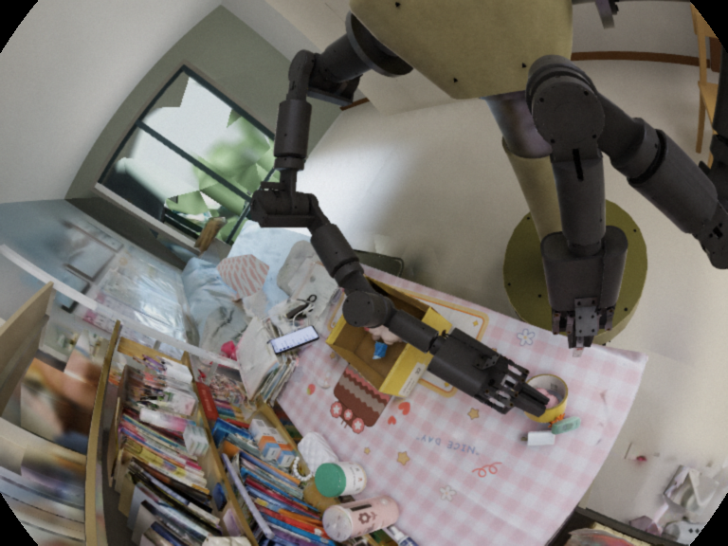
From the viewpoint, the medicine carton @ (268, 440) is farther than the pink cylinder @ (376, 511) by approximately 11 inches.
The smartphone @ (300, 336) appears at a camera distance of 38 inches.
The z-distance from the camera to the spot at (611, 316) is 11 inches.
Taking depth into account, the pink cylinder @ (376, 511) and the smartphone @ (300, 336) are 24 inches apart.
